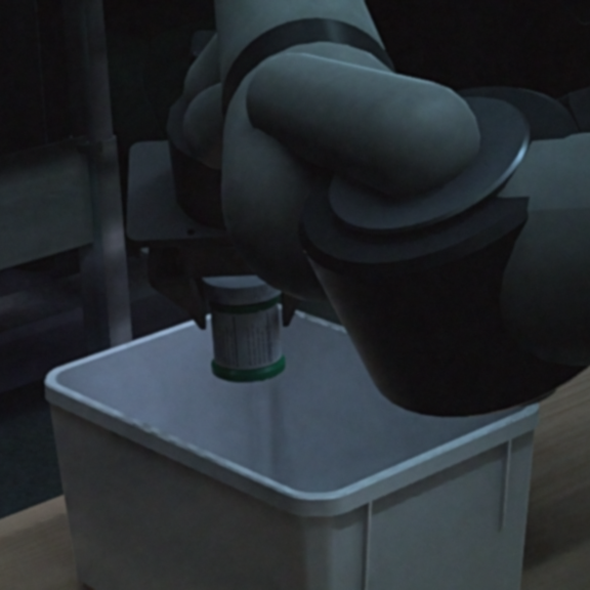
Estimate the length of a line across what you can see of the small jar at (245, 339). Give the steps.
Physical span: about 4.2 cm
Edge pixels: (243, 304), (249, 382)
Span in pixels = sqrt((249 - 243)^2 + (382 - 304)^2) = 78 px
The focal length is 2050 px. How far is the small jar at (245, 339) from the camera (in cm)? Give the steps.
Depth = focal length * physical span / span in pixels = 2050 * 4.2 / 78 = 110.4 cm
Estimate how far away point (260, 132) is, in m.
0.665
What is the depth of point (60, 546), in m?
1.250
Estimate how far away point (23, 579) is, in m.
1.213
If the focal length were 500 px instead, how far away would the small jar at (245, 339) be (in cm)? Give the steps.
Depth = focal length * physical span / span in pixels = 500 * 4.2 / 78 = 26.9 cm
